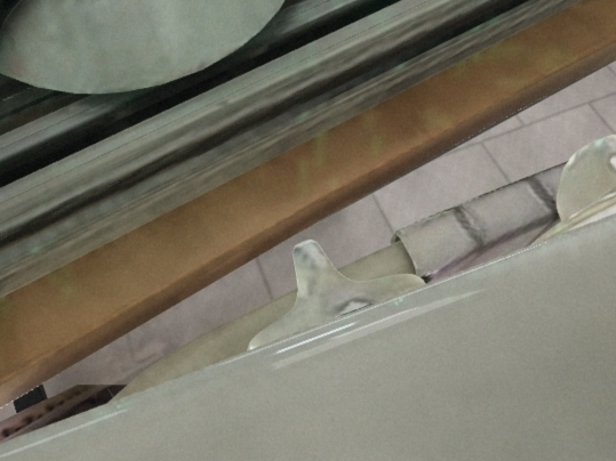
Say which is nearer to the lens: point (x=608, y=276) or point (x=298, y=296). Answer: Point (x=608, y=276).
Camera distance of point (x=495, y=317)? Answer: 63 mm.
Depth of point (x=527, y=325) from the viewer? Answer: 62 mm.
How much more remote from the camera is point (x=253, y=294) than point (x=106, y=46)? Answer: 878 mm.
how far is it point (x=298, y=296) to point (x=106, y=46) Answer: 117 mm.
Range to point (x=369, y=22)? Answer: 210 mm.
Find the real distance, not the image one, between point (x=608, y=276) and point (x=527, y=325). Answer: 13 mm.
